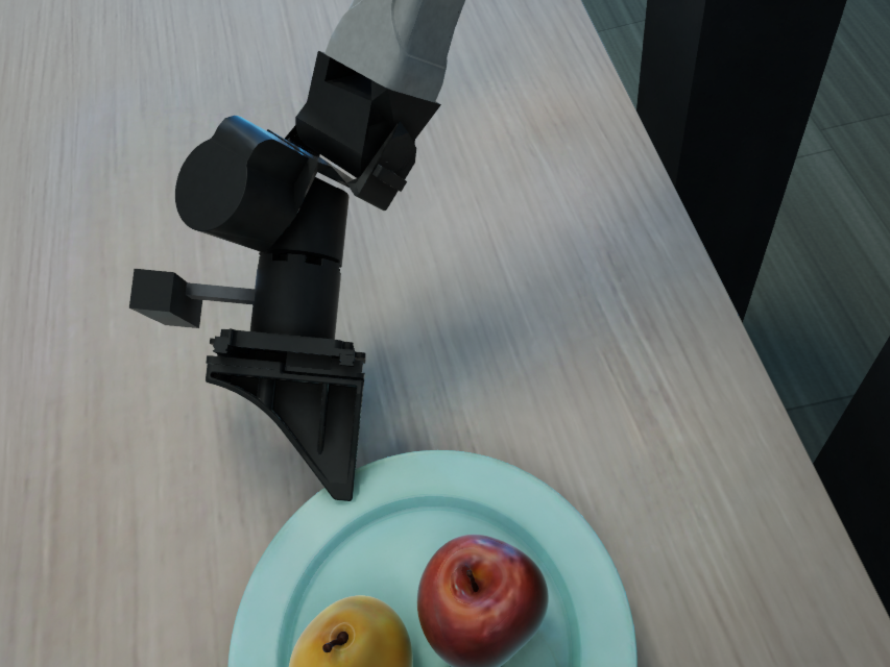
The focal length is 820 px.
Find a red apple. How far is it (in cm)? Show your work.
Position in the image: (476, 617)
Endpoints: (432, 647), (525, 553)
Size in the image = sqrt((525 - 432)**2 + (647 - 553)**2) = 132 px
Real size ~ 7.0 cm
Depth = focal length * real size / size in the image = 820 * 7.0 / 132 = 43.5 cm
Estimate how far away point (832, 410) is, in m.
1.262
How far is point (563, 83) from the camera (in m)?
0.788
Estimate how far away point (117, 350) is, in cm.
70.3
